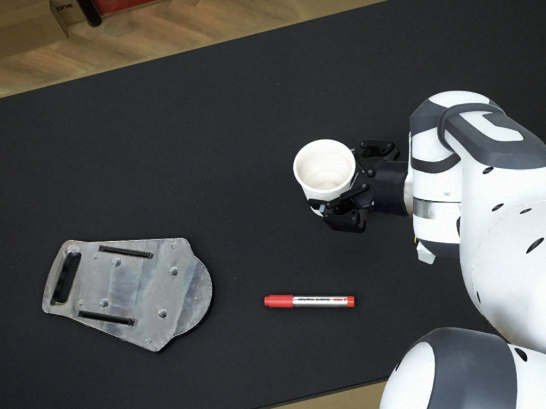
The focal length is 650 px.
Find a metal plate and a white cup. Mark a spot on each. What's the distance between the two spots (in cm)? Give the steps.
Metal plate: at (137, 279), depth ≈ 105.7 cm
White cup: at (329, 170), depth ≈ 101.3 cm
Difference across the image ≈ 35.4 cm
Depth difference = 105.7 − 101.3 = 4.4 cm
Straight-line distance = √(difference across the image² + depth difference²) = √(35.4² + 4.4²) = 35.7 cm
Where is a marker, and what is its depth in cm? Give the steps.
Location: (350, 300)
Opposite edges: (292, 301), (353, 301)
Apparent span = 353 − 292 = 61 px
Actual span ≈ 9.4 cm
Depth = focal length × actual span ÷ apparent span = 650 × 9.4 ÷ 61 = 100.2 cm
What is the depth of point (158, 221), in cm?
112.0
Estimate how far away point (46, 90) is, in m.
1.27
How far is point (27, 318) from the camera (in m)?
1.08
